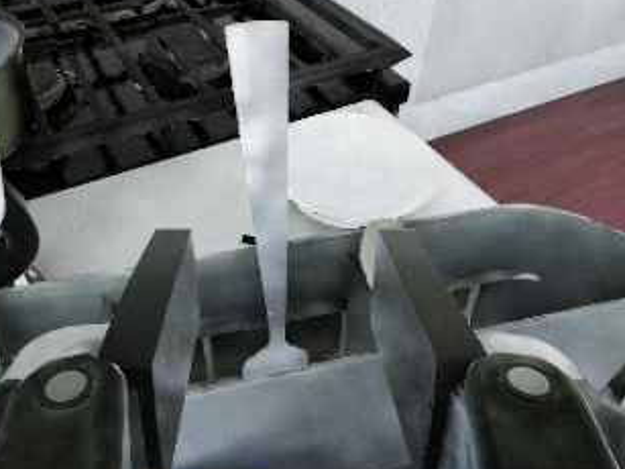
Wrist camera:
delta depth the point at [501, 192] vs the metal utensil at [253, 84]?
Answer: That's about 1694 mm.
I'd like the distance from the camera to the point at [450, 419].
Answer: Depth: 69 mm.
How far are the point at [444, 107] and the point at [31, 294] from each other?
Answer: Straight line: 1935 mm.
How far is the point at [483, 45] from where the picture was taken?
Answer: Close to 1866 mm.
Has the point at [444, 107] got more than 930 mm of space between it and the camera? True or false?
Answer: true
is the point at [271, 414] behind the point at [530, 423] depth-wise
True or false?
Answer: true
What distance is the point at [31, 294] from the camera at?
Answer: Depth: 185 mm.
